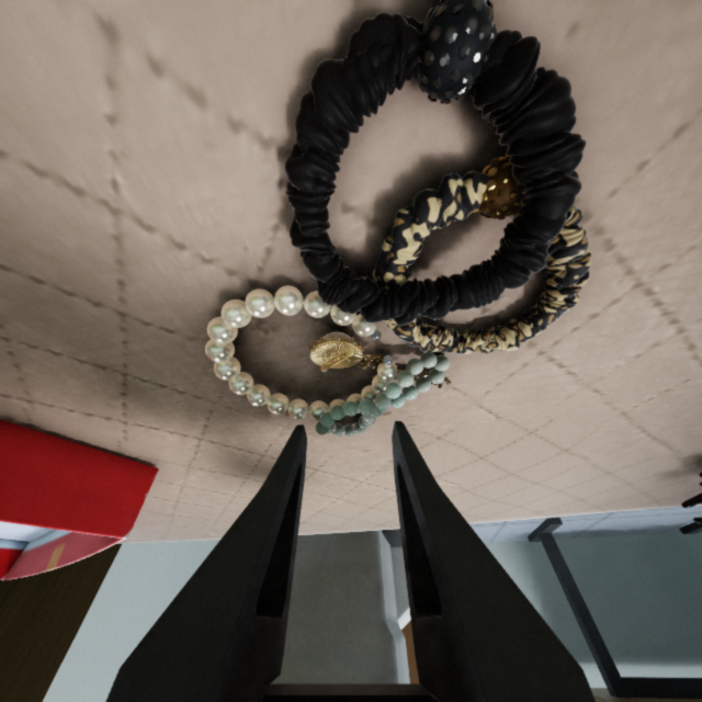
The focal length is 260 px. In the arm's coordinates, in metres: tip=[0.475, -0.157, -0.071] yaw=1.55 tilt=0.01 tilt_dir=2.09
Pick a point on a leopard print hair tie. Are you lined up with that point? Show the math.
Leopard print hair tie: pixel (561, 286)
Going straight down, the gripper lands at: (348, 409)
Gap right in the image: about 0.062 m
Gap up in the image: about 0.069 m
Image right, in the arm's axes = (cos(yaw), sin(yaw)) = (cos(1.55), sin(1.55)) = (0.021, 1.000)
Image up, in the arm's axes = (-sin(yaw), cos(yaw)) = (-1.000, 0.021)
Move = gap right * image right + gap up * image up = 0.062 * (0.021, 1.000) + 0.069 * (-1.000, 0.021) = (-0.068, 0.063) m
Goal = tip + move = (0.475, -0.157) + (-0.068, 0.063) = (0.407, -0.094) m
Distance to move = sqrt((-0.068)^2 + 0.063^2) = 0.093 m
Lined up (within 0.02 m)? 0.093 >= 0.02, so no
